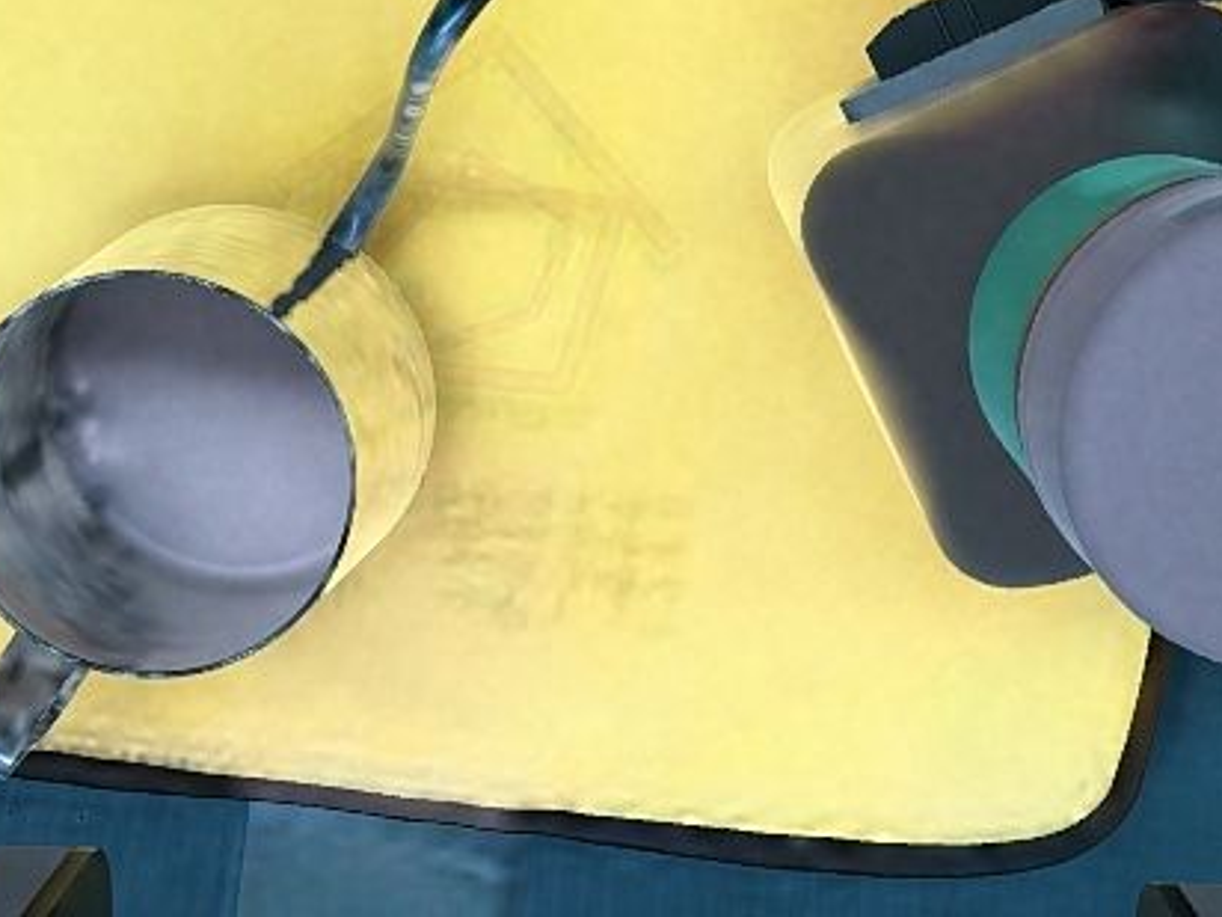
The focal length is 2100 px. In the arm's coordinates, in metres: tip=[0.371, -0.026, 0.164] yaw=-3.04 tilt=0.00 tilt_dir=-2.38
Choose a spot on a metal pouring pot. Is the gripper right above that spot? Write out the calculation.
Metal pouring pot: at (72, 440)
Where the gripper would land: (637, 414)
Error right in the picture ≈ -0.105 m
Error up in the picture ≈ -0.008 m
Picture right, in the arm's axes = (cos(yaw), sin(yaw)) = (cos(-3.04), sin(-3.04)) = (-0.995, -0.101)
Picture up, in the arm's axes = (-sin(yaw), cos(yaw)) = (0.101, -0.995)
Move = error right × picture right + error up × picture up = -0.105 × (-0.995, -0.101) + (-0.008) × (0.101, -0.995) = (0.104, 0.019) m
Goal = tip + move = (0.371, -0.026) + (0.104, 0.019) = (0.475, -0.007) m
Length of the move = √(0.104² + 0.019²) = 0.106 m
Lined up (within 0.02 m)? 0.106 ≥ 0.02, so no
